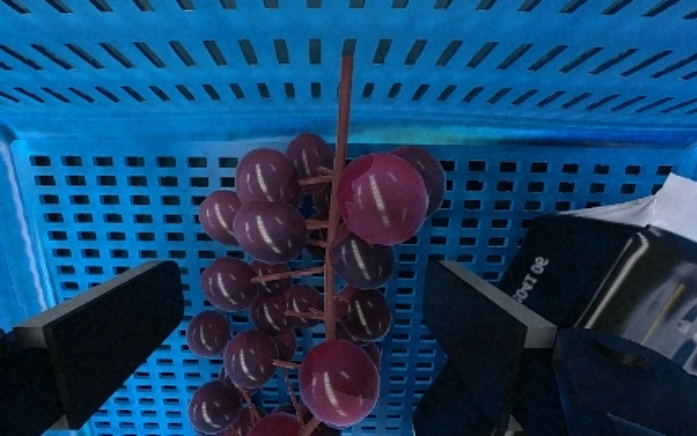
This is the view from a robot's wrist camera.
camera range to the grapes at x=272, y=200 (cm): 6
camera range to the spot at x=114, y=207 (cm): 9
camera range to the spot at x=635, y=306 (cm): 7
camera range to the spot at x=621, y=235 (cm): 7
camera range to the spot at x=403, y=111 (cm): 9
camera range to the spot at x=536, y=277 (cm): 9
